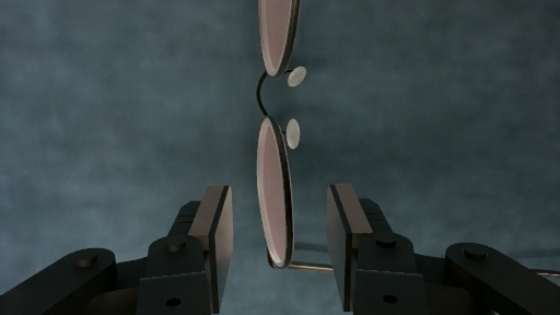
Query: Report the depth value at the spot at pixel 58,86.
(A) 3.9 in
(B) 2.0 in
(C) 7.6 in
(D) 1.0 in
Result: C
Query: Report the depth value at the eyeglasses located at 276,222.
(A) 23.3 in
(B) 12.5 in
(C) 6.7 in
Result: C
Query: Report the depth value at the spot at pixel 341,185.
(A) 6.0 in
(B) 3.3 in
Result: A
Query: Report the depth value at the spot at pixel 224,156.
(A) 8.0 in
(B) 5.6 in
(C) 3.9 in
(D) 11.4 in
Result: A
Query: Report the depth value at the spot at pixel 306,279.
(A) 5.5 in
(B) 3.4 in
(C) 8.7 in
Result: C
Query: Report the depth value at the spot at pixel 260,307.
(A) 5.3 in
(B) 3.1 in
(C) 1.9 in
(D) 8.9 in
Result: D
